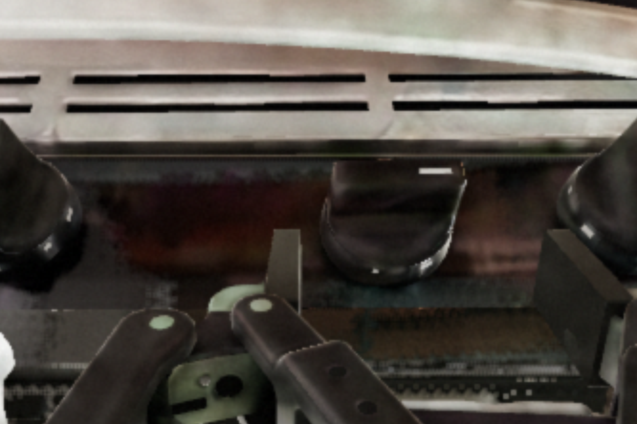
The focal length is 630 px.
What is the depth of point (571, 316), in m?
0.145
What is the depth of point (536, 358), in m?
0.217
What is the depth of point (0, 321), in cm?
22.4
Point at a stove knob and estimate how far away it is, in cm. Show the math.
Position in the image: (364, 230)
Endpoints: (319, 221), (453, 225)
Span in pixels = sqrt((453 - 319)^2 + (225 - 221)^2) = 134 px
Actual span: about 5.1 cm
Distance = focal length * actual span / span in pixels = 630 * 5.1 / 134 = 24.0 cm
